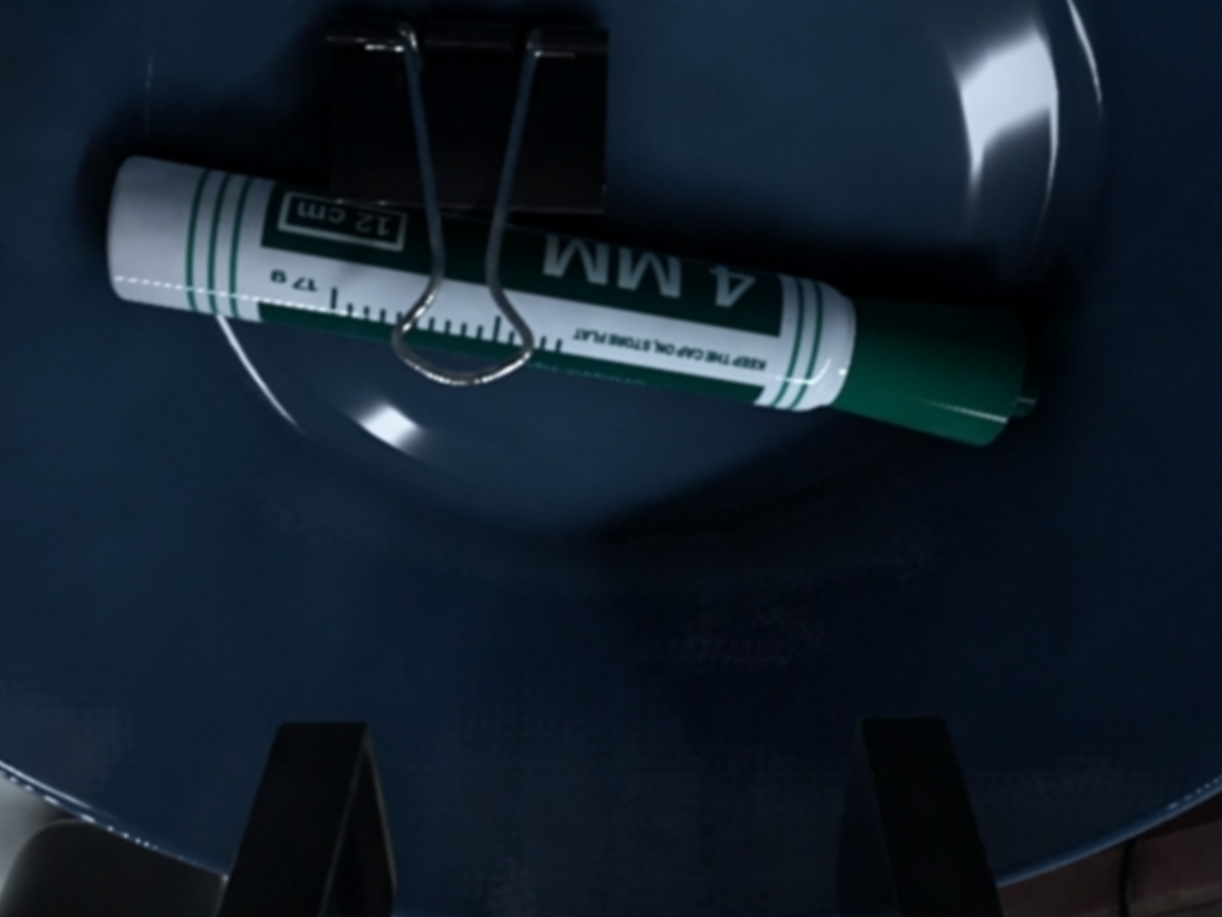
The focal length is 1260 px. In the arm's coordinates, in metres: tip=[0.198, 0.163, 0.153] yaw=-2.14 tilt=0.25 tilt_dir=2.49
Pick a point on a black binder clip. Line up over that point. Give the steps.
Black binder clip: at (470, 161)
Going straight down, the gripper lands at: (630, 292)
Gap right in the image: about -0.019 m
Gap up in the image: about 0.016 m
Image right, in the arm's axes = (cos(yaw), sin(yaw)) = (cos(-2.14), sin(-2.14)) = (-0.539, -0.842)
Image up, in the arm's axes = (-sin(yaw), cos(yaw)) = (0.842, -0.539)
Move = gap right * image right + gap up * image up = -0.019 * (-0.539, -0.842) + 0.016 * (0.842, -0.539) = (0.024, 0.007) m
New position = tip + move = (0.198, 0.163) + (0.024, 0.007) = (0.222, 0.170) m
Distance to move = sqrt(0.024^2 + 0.007^2) = 0.025 m
Already lined up (within 0.02 m)? 0.025 >= 0.02, so no
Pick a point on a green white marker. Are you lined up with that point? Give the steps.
Green white marker: at (590, 319)
Going straight down, the gripper lands at: (630, 292)
Gap right in the image: about -0.006 m
Gap up in the image: about -0.002 m
Image right, in the arm's axes = (cos(yaw), sin(yaw)) = (cos(-2.14), sin(-2.14)) = (-0.539, -0.842)
Image up, in the arm's axes = (-sin(yaw), cos(yaw)) = (0.842, -0.539)
Move = gap right * image right + gap up * image up = -0.006 * (-0.539, -0.842) + (-0.002) * (0.842, -0.539) = (0.002, 0.006) m
New position = tip + move = (0.198, 0.163) + (0.002, 0.006) = (0.200, 0.169) m
Distance to move = sqrt(0.002^2 + 0.006^2) = 0.006 m
Lined up (within 0.02 m)? 0.006 < 0.02, so yes
